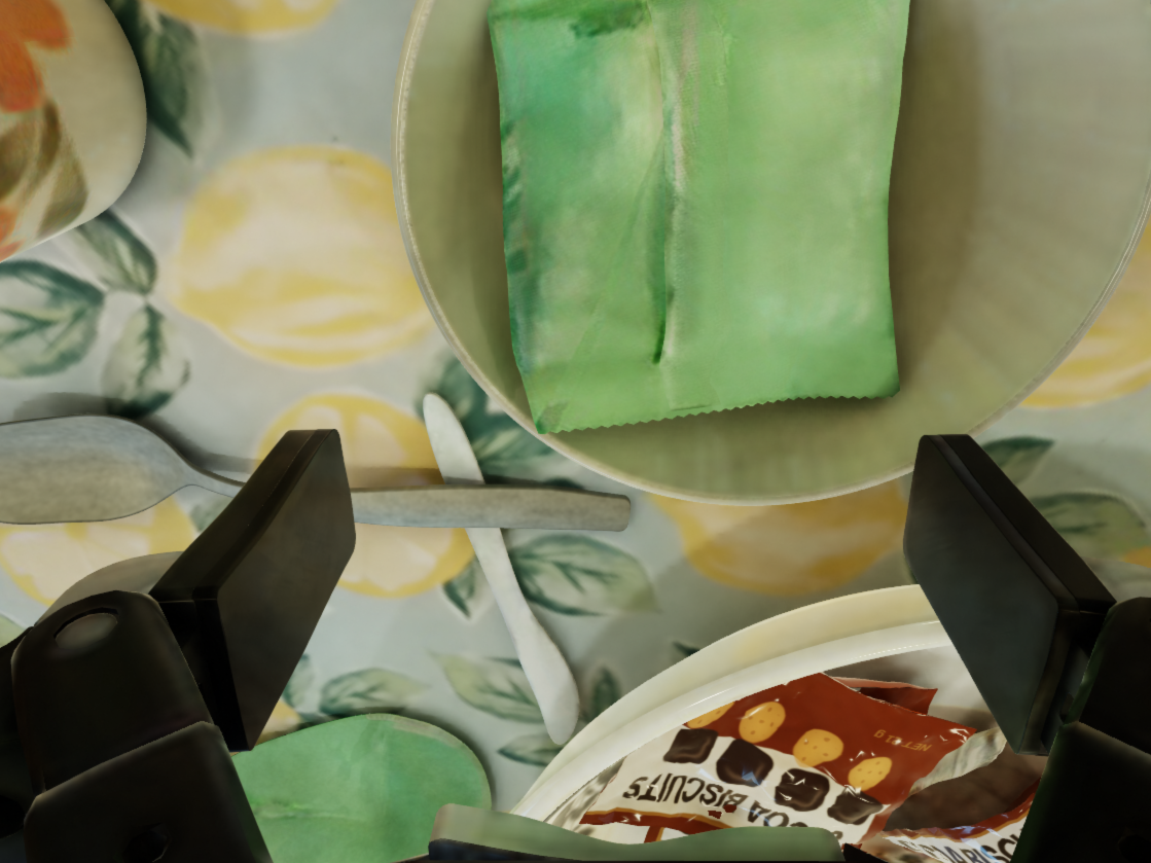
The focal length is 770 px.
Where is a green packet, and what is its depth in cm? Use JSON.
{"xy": [661, 214], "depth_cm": 15.3}
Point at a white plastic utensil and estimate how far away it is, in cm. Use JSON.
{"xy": [552, 697], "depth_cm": 28.6}
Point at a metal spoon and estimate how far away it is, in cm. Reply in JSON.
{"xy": [13, 454], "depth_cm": 23.3}
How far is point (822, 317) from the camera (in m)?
0.17
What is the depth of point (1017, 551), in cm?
8.5
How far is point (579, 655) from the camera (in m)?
0.28
